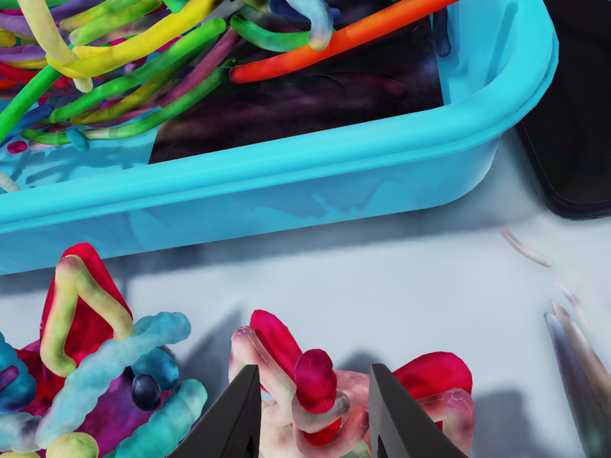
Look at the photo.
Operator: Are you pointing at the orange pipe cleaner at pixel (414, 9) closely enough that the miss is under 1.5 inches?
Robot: no
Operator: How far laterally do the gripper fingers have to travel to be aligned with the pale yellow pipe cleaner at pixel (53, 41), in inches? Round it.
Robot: My estimate is 3 inches to the left.
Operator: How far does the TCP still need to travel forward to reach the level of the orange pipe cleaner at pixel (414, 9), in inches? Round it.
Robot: Roughly 3 inches.
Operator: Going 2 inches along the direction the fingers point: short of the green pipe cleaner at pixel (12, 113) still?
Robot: yes
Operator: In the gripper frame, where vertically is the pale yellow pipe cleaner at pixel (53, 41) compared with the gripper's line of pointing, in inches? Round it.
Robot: Approximately 3 inches up.
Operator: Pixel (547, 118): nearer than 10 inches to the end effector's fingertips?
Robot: yes
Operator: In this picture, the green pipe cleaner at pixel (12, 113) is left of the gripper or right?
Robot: Left, that's it.
